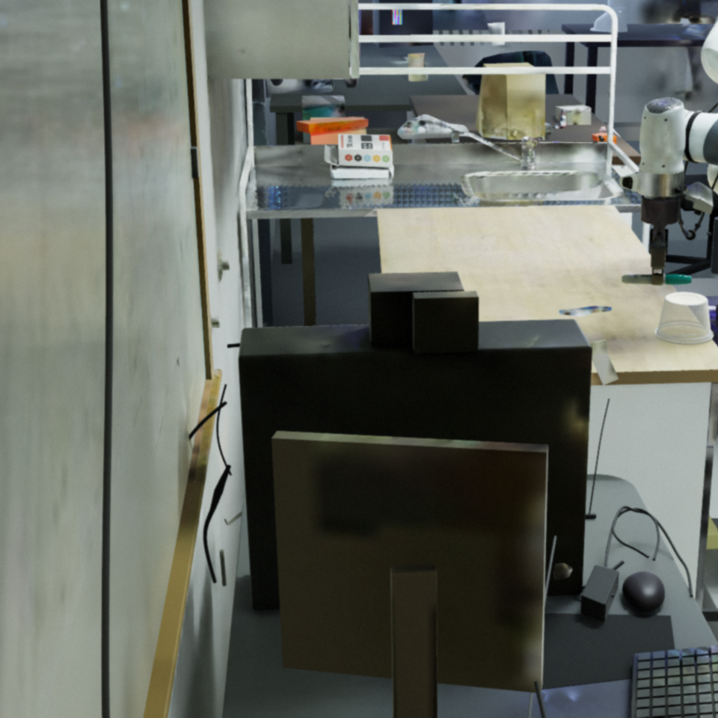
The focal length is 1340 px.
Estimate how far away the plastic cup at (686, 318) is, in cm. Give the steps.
Physical span ≈ 9.7 cm
Endpoints: (660, 318), (709, 318)
Span in pixels = 709 - 660 = 49 px
Depth = focal length × physical span / span in pixels = 1340 × 9.7 / 49 = 265.3 cm
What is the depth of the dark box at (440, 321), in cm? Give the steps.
Physical span ≈ 9.4 cm
Endpoints: (412, 322), (478, 321)
Span in pixels = √((478 - 412)² + (322 - 321)²) = 66 px
Depth = focal length × physical span / span in pixels = 1340 × 9.4 / 66 = 190.8 cm
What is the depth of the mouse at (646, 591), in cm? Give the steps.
Physical span ≈ 6.6 cm
Endpoints: (622, 591), (664, 591)
Span in pixels = 664 - 622 = 42 px
Depth = focal length × physical span / span in pixels = 1340 × 6.6 / 42 = 210.6 cm
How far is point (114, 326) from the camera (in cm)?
132.6
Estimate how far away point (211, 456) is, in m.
2.552
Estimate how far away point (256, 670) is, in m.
1.909
